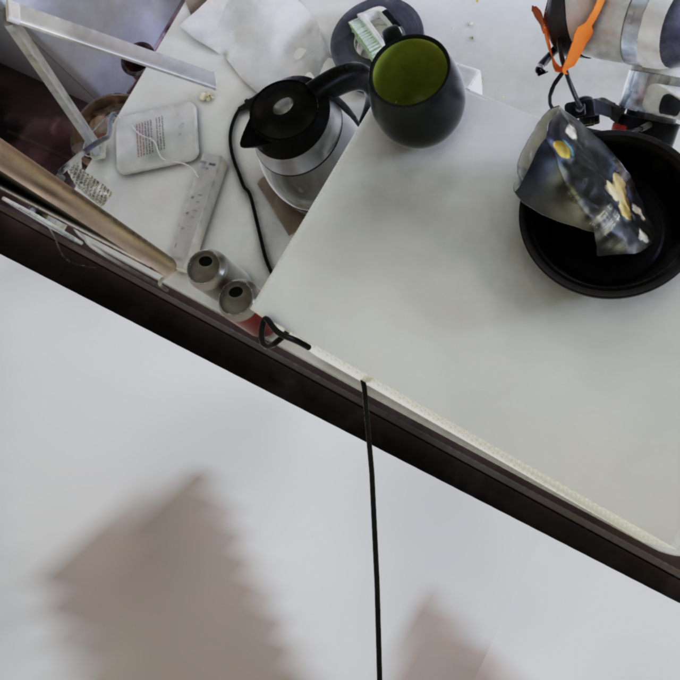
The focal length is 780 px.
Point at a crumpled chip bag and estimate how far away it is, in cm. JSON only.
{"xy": [594, 197], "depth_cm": 75.6}
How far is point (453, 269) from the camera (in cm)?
87.0
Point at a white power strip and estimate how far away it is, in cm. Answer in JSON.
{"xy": [200, 219], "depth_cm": 129.2}
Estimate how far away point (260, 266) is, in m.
1.278
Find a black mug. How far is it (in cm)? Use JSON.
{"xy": [409, 71], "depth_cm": 89.8}
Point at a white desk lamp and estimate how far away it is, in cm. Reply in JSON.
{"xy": [95, 38], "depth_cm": 110.1}
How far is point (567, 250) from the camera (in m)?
0.837
